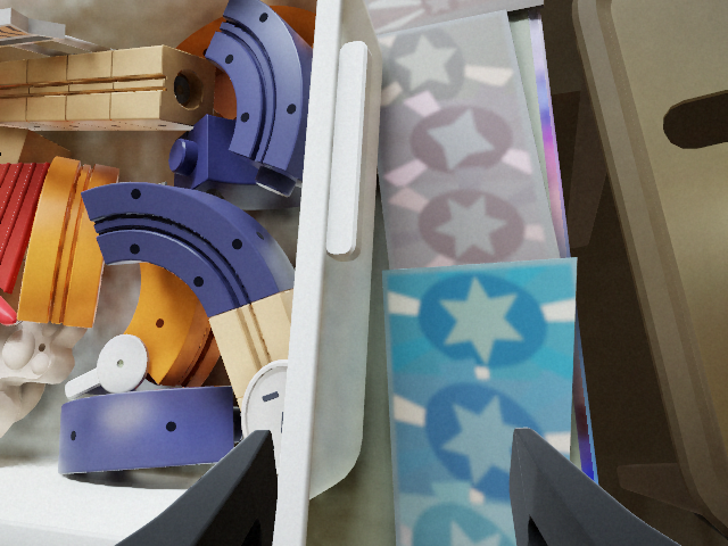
For this image, determine the depth of the long tan track @ 41,98. Answer in centimetres. Leave out the unit.
33.8
Tell me how much more distant the white signal @ 129,353 is than pixel 292,327. Answer in centimetres. Leave out the unit.
9.9
Distance of pixel 365,473 from the lens? Answer in centimetres. Leave out the unit.
29.3
Estimate the extra distance from the camera to pixel 350,360 compared with pixel 312,242. Answer in centimetres. Leave out the unit.
6.3
Between pixel 258,175 and the long tan track @ 41,98, how far is it? Answer in centimetres. Leave out the unit.
15.3
Which is nearest the camera out of pixel 258,175 and pixel 25,211?
pixel 258,175
How far from the camera would you say pixel 121,85 is? Answer in centimetres. Leave out the unit.
30.6
Taking depth into account, what's the distance between pixel 365,473 and the white signal @ 129,353? Answer in centimetres. Leave out the unit.
12.2
